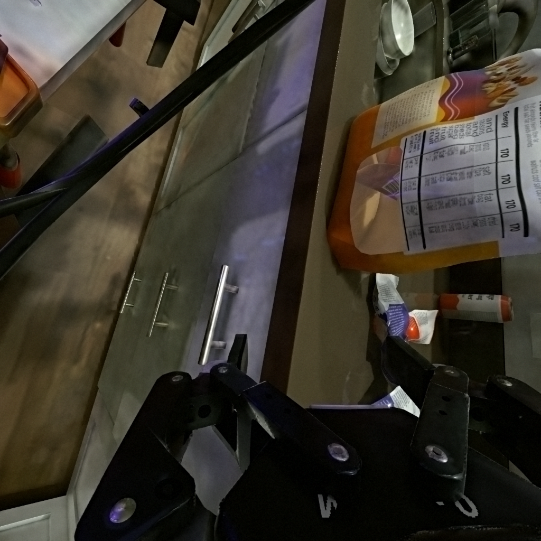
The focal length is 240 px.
Relative to the camera, pixel (x=144, y=258) sits at a depth of 79.2 cm.
Seen from the camera, of pixel (x=423, y=120) and the purple white sachet near (x=386, y=306) the further one is the purple white sachet near (x=386, y=306).
Pixel (x=140, y=332) is at a depth of 61.1 cm.
The purple white sachet near (x=386, y=306) and the white bowl near (x=401, y=16) sit about 101.1 cm from each other.
Seen from the camera, pixel (x=88, y=31) lies further off than pixel (x=312, y=446) by about 11.5 cm.
With pixel (x=127, y=384) set to zero depth, pixel (x=80, y=156) sits at 23.5 cm.
